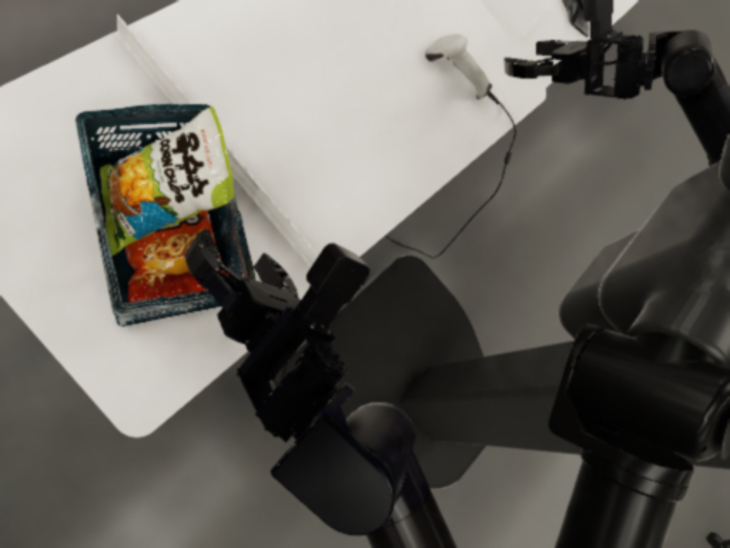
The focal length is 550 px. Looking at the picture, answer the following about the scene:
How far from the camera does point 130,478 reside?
1.524m

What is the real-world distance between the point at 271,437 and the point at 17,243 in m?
1.009

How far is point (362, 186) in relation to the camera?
1.126m

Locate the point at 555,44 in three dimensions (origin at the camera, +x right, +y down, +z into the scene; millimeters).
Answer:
(385, -463, 1119)

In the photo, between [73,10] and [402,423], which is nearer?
[402,423]

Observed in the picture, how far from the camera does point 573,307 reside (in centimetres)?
75.6

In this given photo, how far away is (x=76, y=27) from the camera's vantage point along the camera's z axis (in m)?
1.732

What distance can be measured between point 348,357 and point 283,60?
31.31 inches

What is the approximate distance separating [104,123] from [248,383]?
19.78 inches

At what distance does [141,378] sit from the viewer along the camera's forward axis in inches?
35.54

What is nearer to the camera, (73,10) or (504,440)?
(504,440)

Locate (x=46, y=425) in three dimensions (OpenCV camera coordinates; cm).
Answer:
(-85.1, 40.6, 147.8)

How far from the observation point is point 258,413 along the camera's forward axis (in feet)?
1.760

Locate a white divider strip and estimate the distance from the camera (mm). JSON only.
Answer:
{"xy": [280, 216], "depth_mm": 1015}

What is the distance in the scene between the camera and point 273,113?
1087mm

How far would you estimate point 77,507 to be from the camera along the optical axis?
1.465 metres

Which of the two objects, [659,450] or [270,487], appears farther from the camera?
[270,487]

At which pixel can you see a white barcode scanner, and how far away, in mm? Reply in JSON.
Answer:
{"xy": [444, 47], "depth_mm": 1204}

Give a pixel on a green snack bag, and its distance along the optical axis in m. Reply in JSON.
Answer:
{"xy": [191, 177], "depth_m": 0.830}

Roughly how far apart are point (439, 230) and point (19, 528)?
1560mm
